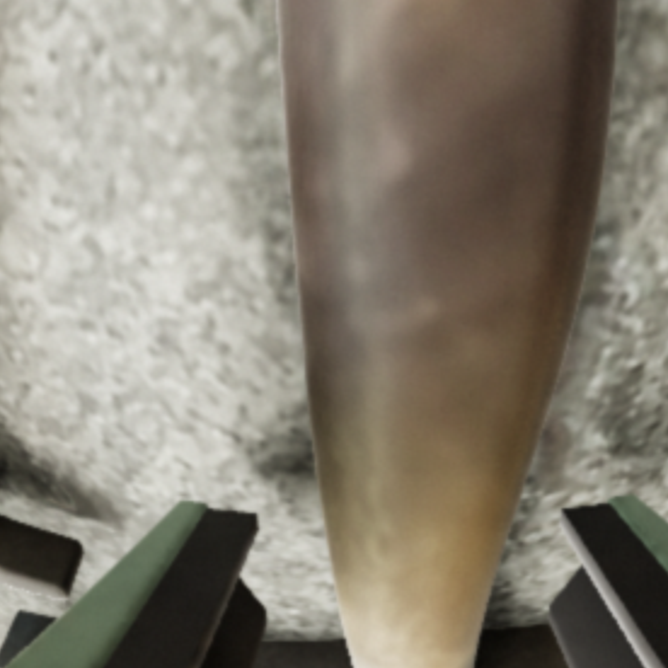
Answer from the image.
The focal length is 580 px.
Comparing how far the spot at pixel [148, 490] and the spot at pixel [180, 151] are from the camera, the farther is the spot at pixel [148, 490].
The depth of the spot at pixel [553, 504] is 9.8 centimeters.
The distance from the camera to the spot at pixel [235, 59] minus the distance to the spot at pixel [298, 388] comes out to -2.4 centimeters.
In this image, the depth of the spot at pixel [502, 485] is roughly 6.7 centimeters.
